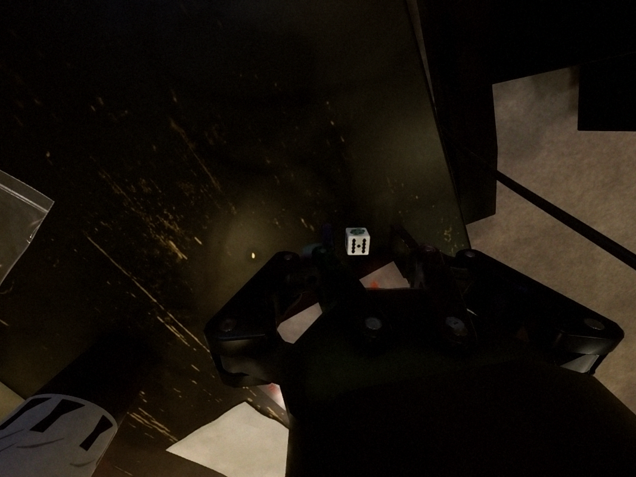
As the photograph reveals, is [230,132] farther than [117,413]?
No

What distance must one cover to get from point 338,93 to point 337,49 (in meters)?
0.02

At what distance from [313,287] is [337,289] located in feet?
0.13

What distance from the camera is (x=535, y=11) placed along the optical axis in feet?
0.69

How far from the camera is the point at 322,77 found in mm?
142

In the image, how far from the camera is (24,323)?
22.0 centimetres

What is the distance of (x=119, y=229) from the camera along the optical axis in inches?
7.11

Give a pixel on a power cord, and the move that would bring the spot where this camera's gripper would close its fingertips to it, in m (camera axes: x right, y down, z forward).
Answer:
[601, 238], offset (0.163, 0.003, -0.008)

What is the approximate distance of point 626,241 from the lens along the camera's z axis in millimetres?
665

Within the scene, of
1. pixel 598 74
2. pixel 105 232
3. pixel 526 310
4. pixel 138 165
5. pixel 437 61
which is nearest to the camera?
pixel 526 310

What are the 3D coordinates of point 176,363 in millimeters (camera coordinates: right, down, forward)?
(-152, 133, 249)

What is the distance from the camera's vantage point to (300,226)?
18.3 centimetres

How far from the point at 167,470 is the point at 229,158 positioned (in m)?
0.48

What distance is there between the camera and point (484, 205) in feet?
1.53

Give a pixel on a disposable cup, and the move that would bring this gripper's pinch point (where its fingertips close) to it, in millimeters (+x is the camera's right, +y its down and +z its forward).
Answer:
(80, 412), offset (-205, 131, -2)

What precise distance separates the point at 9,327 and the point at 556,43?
560 millimetres

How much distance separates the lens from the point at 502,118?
0.52 meters

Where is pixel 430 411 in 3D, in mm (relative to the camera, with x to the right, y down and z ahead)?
(17, 26, 36)

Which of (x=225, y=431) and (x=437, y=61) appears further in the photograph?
(x=437, y=61)
